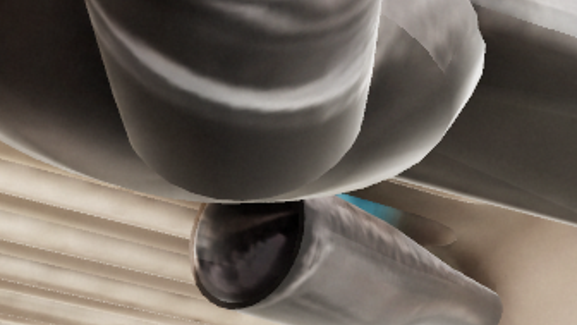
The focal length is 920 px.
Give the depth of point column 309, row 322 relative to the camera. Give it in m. 0.22 m.
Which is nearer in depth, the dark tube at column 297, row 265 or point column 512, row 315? The dark tube at column 297, row 265.
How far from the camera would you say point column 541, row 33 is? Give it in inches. 6 in.
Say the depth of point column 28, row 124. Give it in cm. 13 cm.
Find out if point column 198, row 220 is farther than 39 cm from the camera No.
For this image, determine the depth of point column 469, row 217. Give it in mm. 252 mm.
